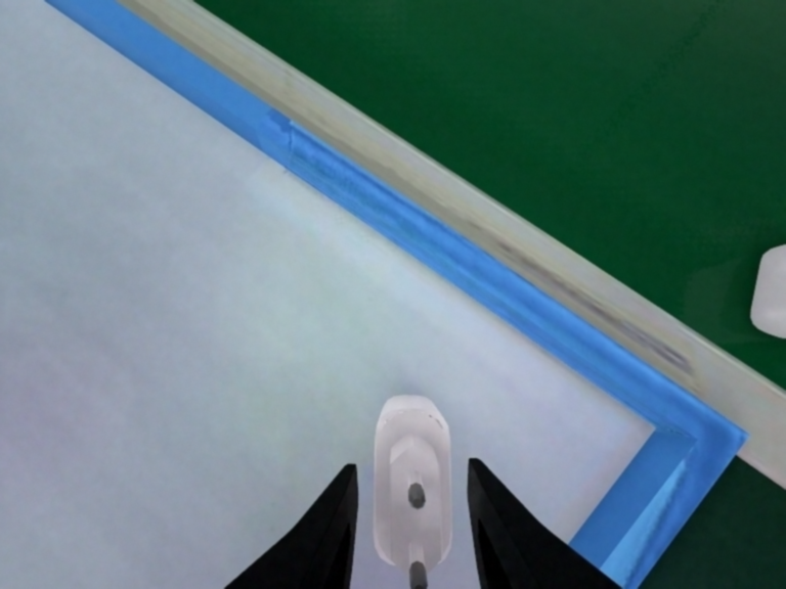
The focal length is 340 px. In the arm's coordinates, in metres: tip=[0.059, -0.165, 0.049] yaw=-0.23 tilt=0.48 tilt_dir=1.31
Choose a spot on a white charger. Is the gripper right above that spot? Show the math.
White charger: pixel (393, 407)
Where the gripper would land: (411, 472)
Error right in the image ≈ -0.006 m
Error up in the image ≈ 0.018 m
Image right, in the arm's axes = (cos(yaw), sin(yaw)) = (cos(-0.23), sin(-0.23)) = (0.974, -0.228)
Image up, in the arm's axes = (-sin(yaw), cos(yaw)) = (0.228, 0.974)
Move = error right × image right + error up × image up = -0.006 × (0.974, -0.228) + 0.018 × (0.228, 0.974) = (-0.002, 0.019) m
Goal = tip + move = (0.059, -0.165) + (-0.002, 0.019) = (0.057, -0.146) m
Distance to move = √((-0.002)² + 0.019²) = 0.019 m
Lined up (within 0.02 m)? 0.019 < 0.02, so yes
